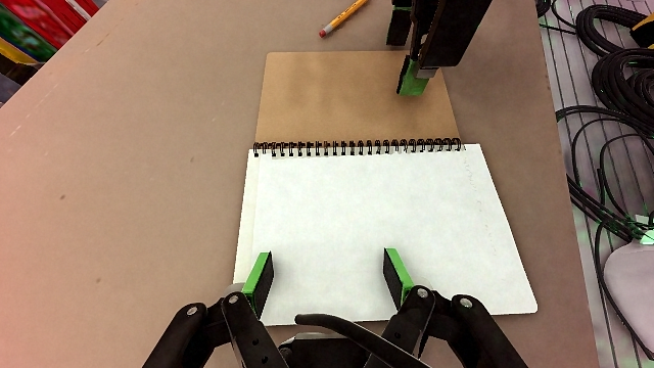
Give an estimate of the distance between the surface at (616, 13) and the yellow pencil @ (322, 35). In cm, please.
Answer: I get 71.9 cm.
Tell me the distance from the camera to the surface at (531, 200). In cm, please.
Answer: 17.8 cm from the camera.
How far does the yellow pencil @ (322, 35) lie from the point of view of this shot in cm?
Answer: Roughly 25.0 cm.
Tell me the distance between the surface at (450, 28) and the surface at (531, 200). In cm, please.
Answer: 16.5 cm or so.
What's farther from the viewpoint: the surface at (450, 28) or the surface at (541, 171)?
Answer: Looks like the surface at (541, 171).
